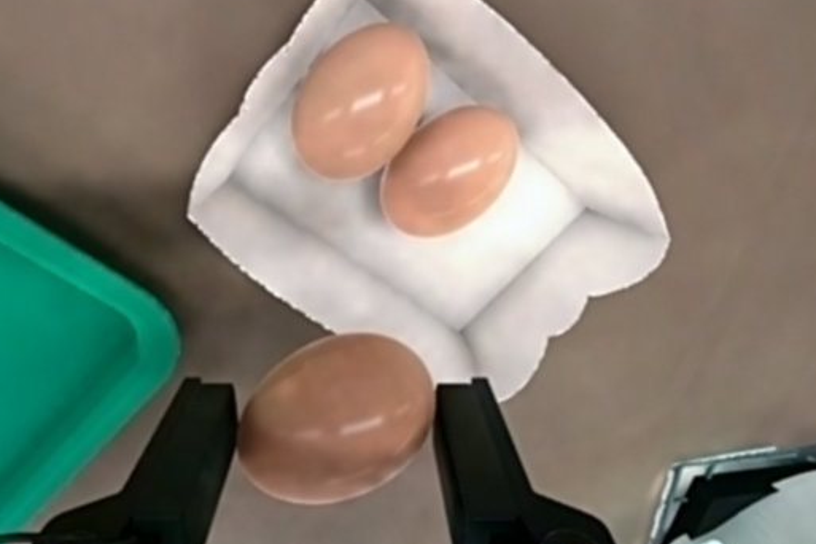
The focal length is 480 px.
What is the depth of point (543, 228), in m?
0.232
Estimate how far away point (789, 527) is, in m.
0.317
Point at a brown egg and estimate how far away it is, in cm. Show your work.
Pixel: (293, 441)
Edge pixels: (241, 466), (429, 373)
Size in pixels = √((429 − 241)² + (466 − 373)²) = 210 px
Real size ≈ 5.5 cm
Distance = focal length × real size / size in pixels = 480 × 5.5 / 210 = 12.6 cm
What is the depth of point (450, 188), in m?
0.169
